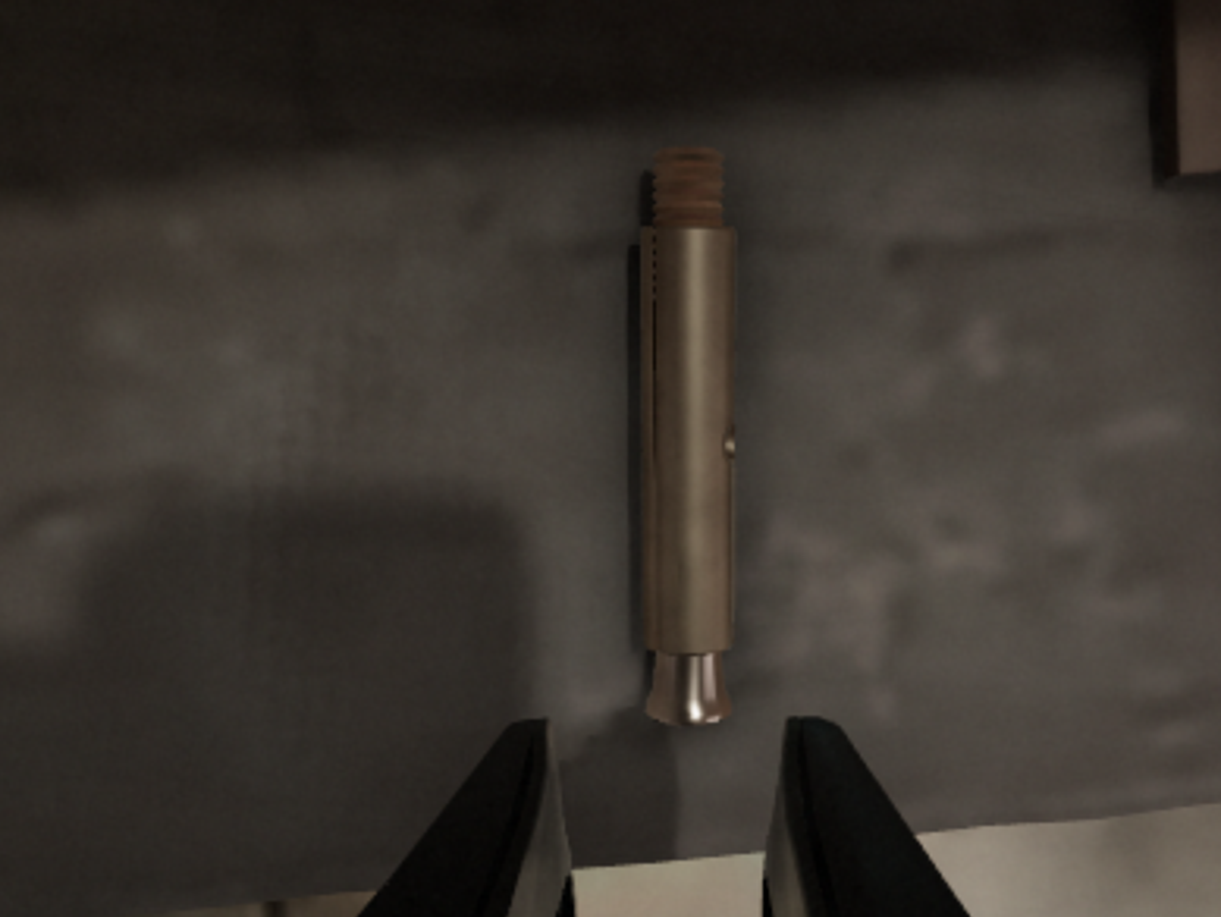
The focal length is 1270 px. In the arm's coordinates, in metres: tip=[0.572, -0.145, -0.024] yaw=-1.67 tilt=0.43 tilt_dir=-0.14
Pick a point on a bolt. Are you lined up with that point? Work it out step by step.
Bolt: at (695, 412)
Going straight down, the gripper lands at: (662, 662)
Error right in the picture ≈ 0.004 m
Error up in the picture ≈ 0.027 m
Picture right, in the arm's axes = (cos(yaw), sin(yaw)) = (cos(-1.67), sin(-1.67)) = (-0.099, -0.995)
Picture up, in the arm's axes = (-sin(yaw), cos(yaw)) = (0.995, -0.099)
Move = error right × picture right + error up × picture up = 0.004 × (-0.099, -0.995) + 0.027 × (0.995, -0.099) = (0.026, -0.007) m
Goal = tip + move = (0.572, -0.145) + (0.026, -0.007) = (0.598, -0.152) m
Distance to move = √(0.026² + (-0.007)²) = 0.027 m
Lined up (within 0.02 m)? 0.027 ≥ 0.02, so no
